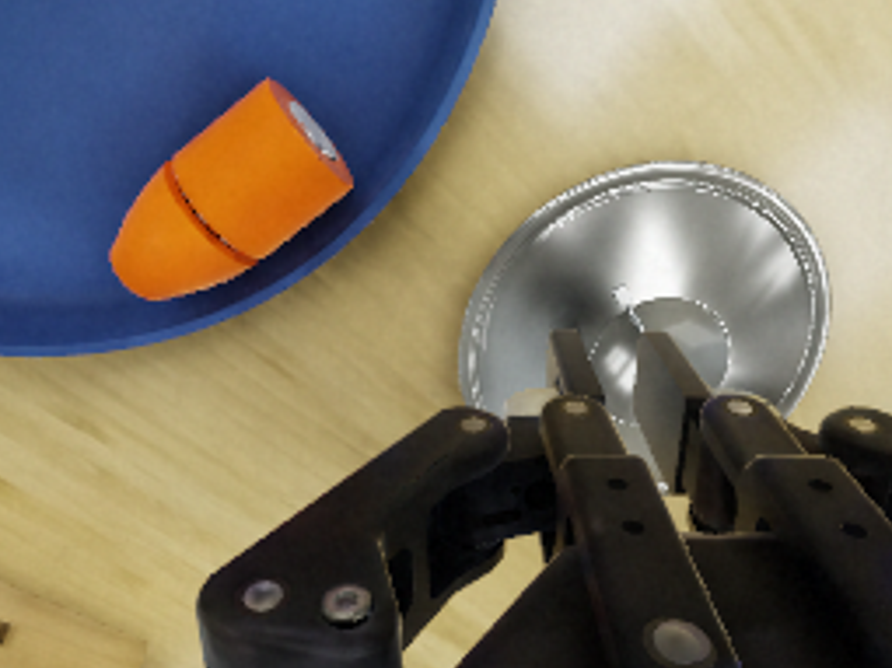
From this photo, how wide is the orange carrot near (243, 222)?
Around 3.1 cm.
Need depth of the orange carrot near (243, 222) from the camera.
Around 16.6 cm.
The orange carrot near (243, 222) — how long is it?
Around 6.2 cm.
